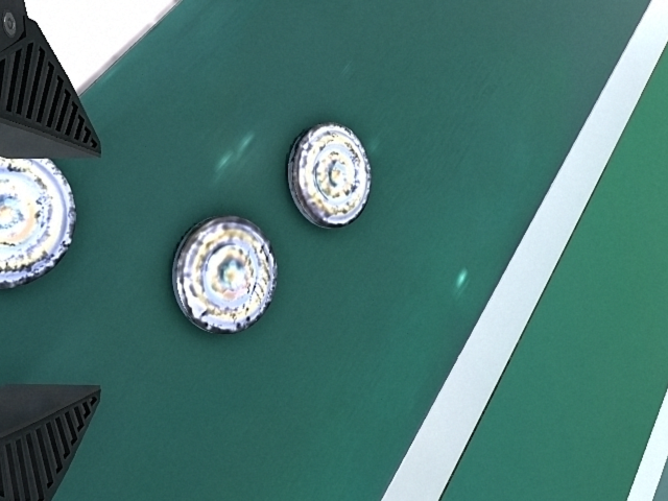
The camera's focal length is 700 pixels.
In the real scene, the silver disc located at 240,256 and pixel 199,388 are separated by 2.2 in, point to point.
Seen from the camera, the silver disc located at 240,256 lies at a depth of 11.0 in.
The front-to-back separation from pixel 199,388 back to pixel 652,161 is 10.4 in.
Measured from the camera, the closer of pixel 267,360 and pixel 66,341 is pixel 66,341.
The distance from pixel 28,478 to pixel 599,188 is 16.7 in.
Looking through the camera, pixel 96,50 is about 9.7 in away.
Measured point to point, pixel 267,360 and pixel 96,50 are 5.5 in apart.
